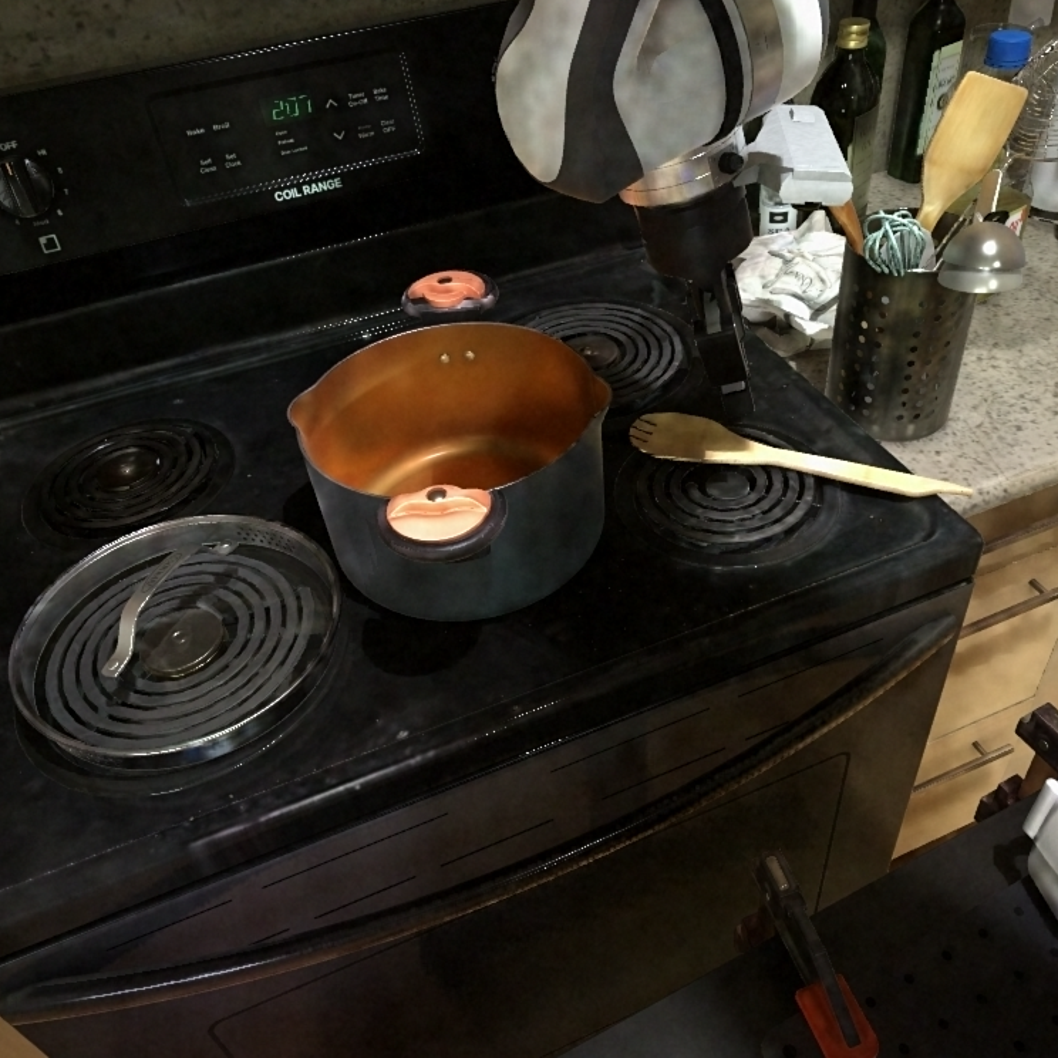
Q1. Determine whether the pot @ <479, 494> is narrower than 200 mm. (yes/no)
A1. No

